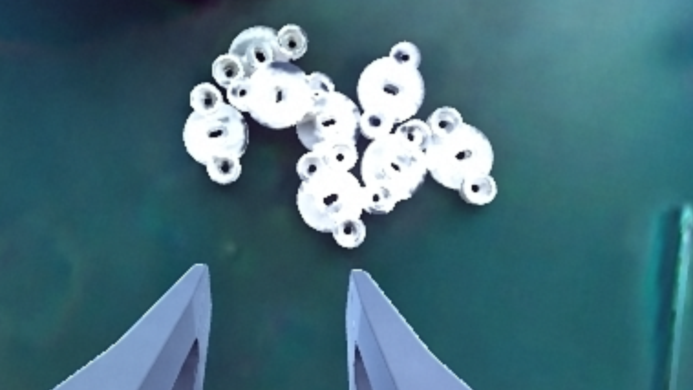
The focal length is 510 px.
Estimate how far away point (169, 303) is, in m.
0.089
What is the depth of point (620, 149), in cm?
14.6
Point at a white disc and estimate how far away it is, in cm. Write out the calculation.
Position in the image: (207, 151)
Opposite edges: (192, 155), (239, 111)
Size in pixels = √((239 - 192)² + (155 - 111)²) = 64 px
Actual size ≈ 1.8 cm
Depth = focal length × actual size / size in pixels = 510 × 1.8 / 64 = 14.3 cm
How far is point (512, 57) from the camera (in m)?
0.149
